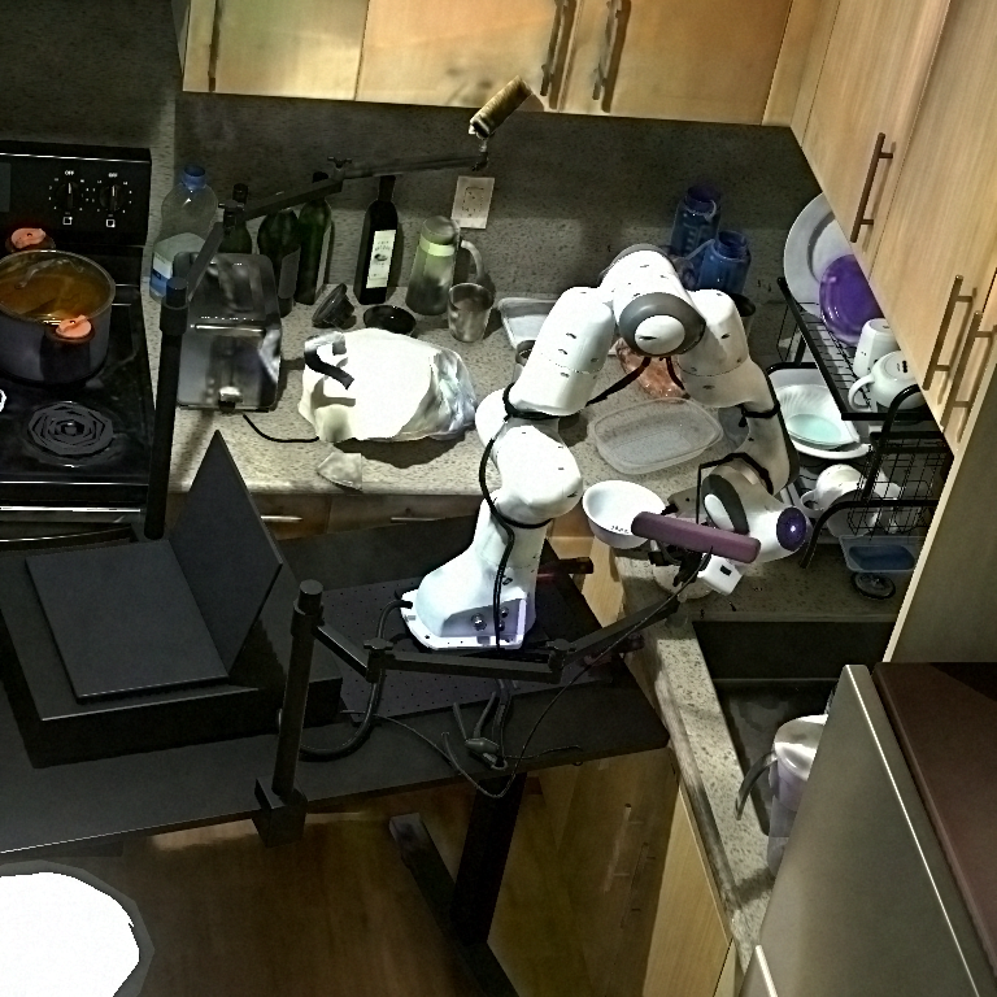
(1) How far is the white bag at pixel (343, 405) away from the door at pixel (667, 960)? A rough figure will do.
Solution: Best guess: 112 centimeters.
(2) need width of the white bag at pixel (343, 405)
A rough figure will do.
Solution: It's about 20 centimeters across.
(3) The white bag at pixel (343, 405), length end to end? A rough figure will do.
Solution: I'd put the white bag at pixel (343, 405) at 31 centimeters.
